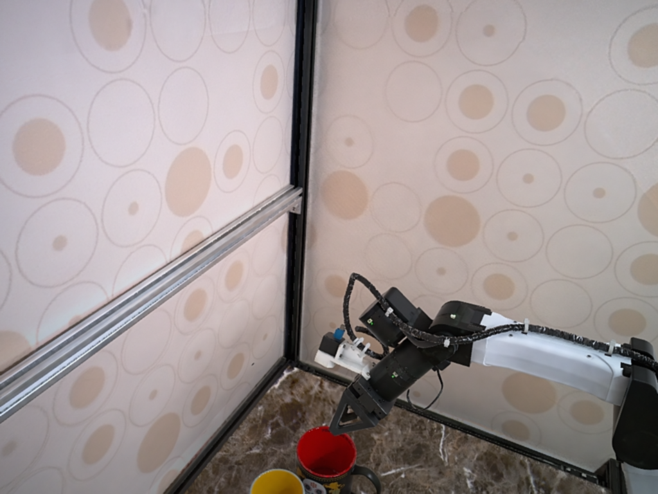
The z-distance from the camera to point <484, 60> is 825 mm.
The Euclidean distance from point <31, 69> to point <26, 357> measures 317 mm.
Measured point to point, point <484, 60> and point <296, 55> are 335 mm apart.
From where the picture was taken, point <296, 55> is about 931 mm away.
